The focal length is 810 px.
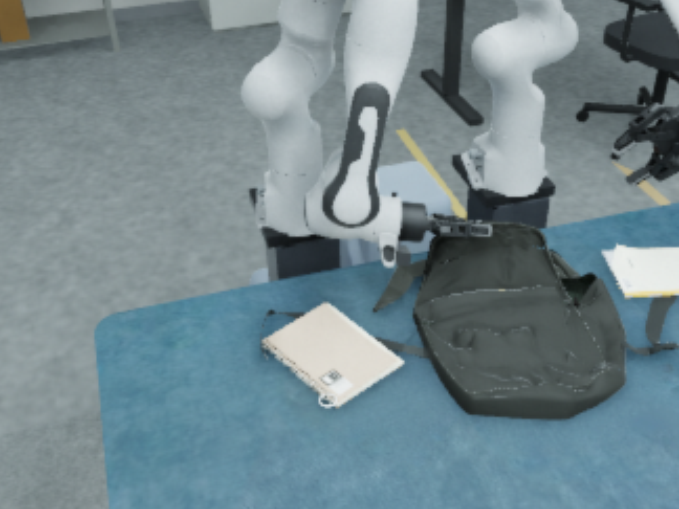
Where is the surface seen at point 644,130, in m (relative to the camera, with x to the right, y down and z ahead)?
(0.518, -0.210, 1.353)

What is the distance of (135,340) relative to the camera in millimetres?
1481

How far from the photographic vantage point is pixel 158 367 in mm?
1423

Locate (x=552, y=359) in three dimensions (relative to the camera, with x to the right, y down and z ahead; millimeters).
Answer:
(364, 179, 1377)

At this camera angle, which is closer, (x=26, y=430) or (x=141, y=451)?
(x=141, y=451)

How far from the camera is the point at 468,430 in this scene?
1.289m

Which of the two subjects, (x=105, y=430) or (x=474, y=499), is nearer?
(x=474, y=499)

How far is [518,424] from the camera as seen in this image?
1296 mm

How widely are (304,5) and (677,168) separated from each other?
2.324 ft

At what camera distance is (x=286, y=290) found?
1585 millimetres

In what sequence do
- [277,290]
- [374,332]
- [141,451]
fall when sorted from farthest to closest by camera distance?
[277,290], [374,332], [141,451]

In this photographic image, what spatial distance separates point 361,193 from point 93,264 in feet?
6.123

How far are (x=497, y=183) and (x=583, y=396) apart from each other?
2.075 feet

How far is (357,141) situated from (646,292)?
2.148 ft

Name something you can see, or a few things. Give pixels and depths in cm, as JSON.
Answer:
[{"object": "white booklet", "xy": [648, 277], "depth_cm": 157.3}, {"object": "tan spiral notebook", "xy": [321, 348], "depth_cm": 143.2}, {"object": "dark backpack", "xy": [541, 319], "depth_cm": 144.8}]

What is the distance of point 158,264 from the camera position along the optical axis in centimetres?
294.9

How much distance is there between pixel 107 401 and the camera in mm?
1363

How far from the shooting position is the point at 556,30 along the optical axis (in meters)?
1.618
